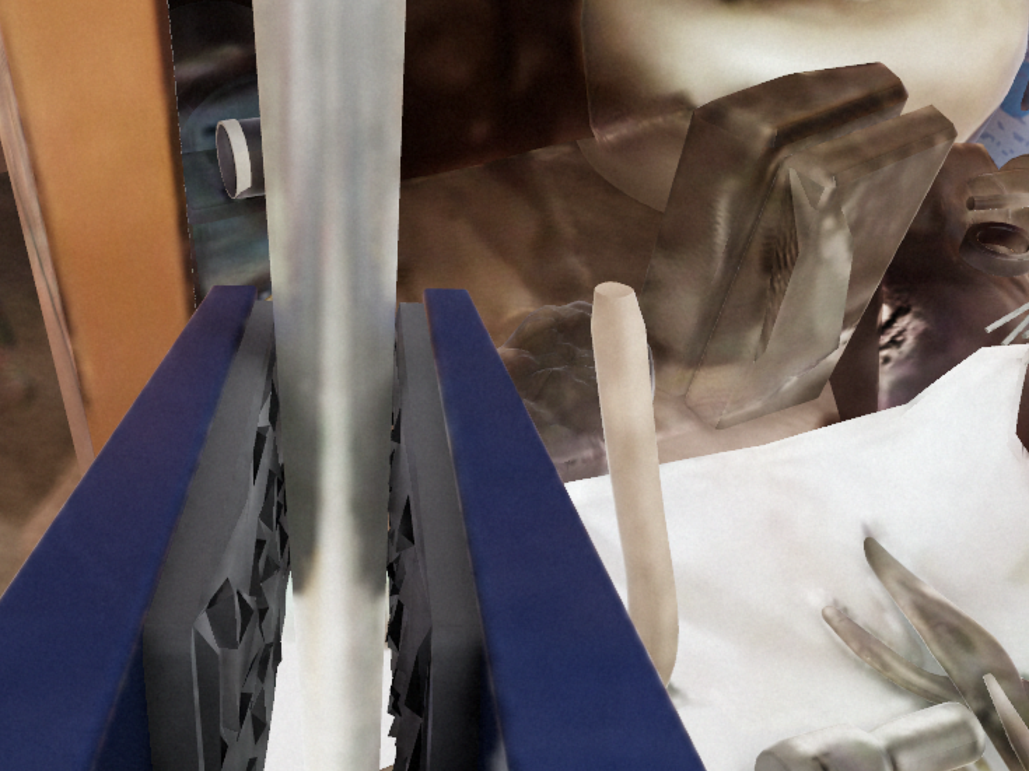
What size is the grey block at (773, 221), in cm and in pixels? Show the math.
Physical span: about 19.9 cm
Opposite edges: (682, 394), (856, 64)
Apparent span = sqrt((856 - 682)^2 + (394 - 64)^2) = 373 px
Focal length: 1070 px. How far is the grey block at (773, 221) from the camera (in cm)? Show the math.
Distance from the camera = focal length * physical span / apparent span = 1070 * 19.9 / 373 = 57.1 cm
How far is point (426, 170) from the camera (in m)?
0.735
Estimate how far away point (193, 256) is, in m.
0.547
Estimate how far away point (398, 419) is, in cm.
7.1
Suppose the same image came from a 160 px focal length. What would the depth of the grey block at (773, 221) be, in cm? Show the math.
Distance from the camera = focal length * physical span / apparent span = 160 * 19.9 / 373 = 8.5 cm
